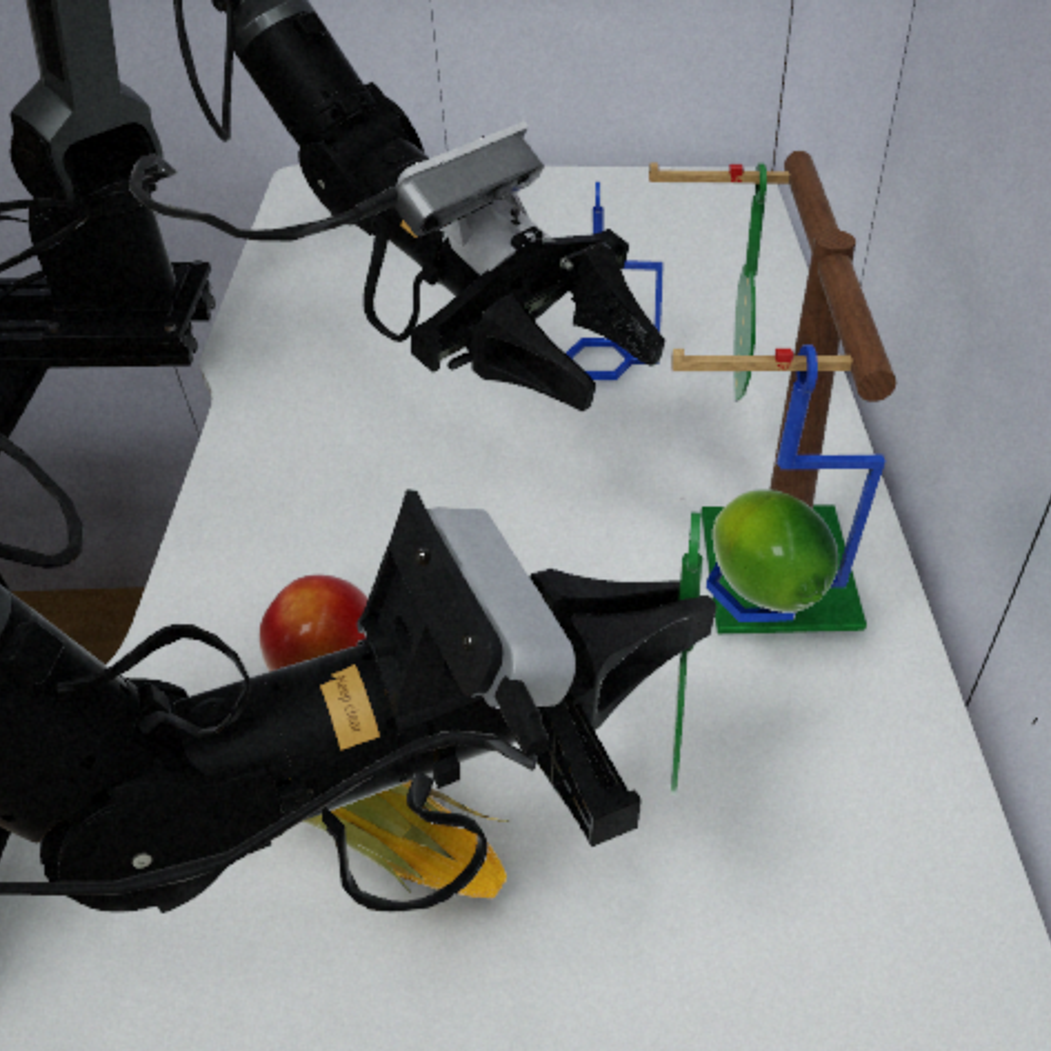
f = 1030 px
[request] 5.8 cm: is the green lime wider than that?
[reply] yes
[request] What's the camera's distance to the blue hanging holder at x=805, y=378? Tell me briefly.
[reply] 53.8 cm from the camera.
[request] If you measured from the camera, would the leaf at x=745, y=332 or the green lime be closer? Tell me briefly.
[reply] Going with the green lime.
